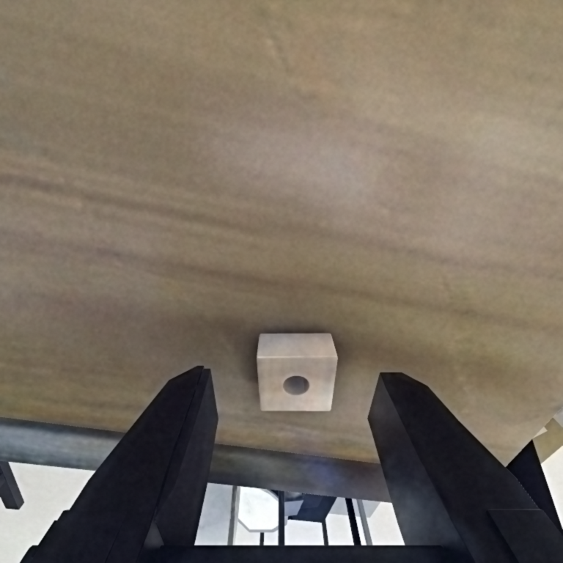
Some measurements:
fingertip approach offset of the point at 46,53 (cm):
2.8
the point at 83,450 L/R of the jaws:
left
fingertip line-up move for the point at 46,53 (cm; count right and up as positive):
(-6.8, +9.5)
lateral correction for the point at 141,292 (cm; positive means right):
-5.9
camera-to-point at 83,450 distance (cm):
14.7
